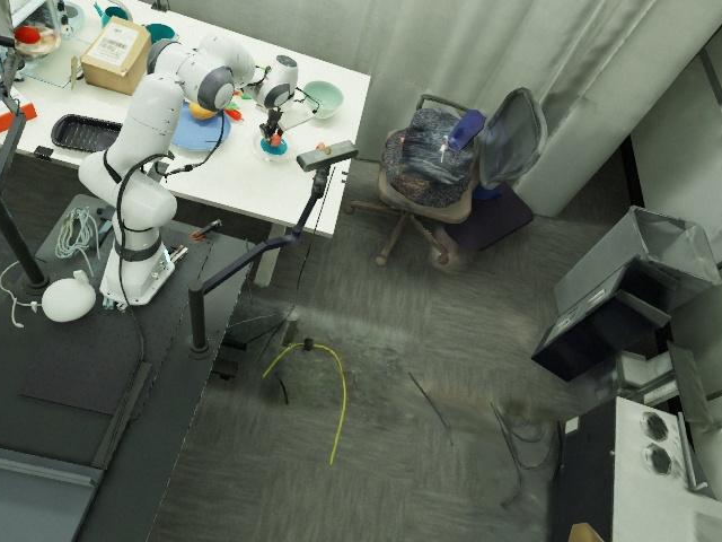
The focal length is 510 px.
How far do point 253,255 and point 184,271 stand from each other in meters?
0.40

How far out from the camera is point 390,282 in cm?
269.1

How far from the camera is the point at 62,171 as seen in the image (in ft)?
8.49

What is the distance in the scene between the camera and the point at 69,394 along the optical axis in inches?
54.34

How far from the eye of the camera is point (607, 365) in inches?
94.19

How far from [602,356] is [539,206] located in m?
1.12

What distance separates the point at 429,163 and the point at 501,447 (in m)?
1.35

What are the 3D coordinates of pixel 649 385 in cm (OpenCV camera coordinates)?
(125.1, 49.7, 215.1)

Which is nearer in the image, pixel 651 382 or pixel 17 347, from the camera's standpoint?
pixel 17 347

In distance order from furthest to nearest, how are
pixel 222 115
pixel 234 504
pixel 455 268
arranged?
pixel 455 268
pixel 234 504
pixel 222 115

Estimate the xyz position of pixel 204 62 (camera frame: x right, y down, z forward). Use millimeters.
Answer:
(-372, -498, 1242)

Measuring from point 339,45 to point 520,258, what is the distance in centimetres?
155.1

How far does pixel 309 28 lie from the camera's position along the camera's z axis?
244.1cm

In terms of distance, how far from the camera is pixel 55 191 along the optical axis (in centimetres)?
252.1

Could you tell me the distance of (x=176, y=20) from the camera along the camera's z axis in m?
2.19

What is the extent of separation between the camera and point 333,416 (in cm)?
225.8

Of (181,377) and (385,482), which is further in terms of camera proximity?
(385,482)
